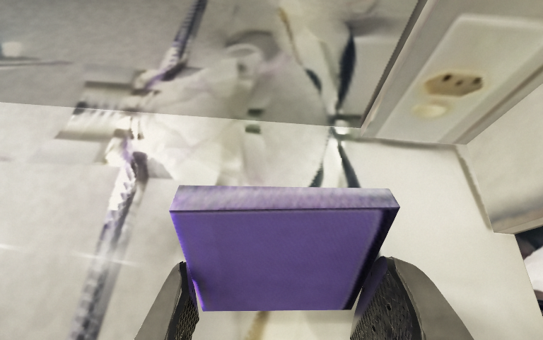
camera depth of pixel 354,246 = 9.4 centimetres
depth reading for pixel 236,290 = 11.4 centimetres
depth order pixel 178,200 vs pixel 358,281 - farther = Pixel 358,281
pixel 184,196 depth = 8.2 centimetres
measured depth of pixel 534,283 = 23.1 centimetres
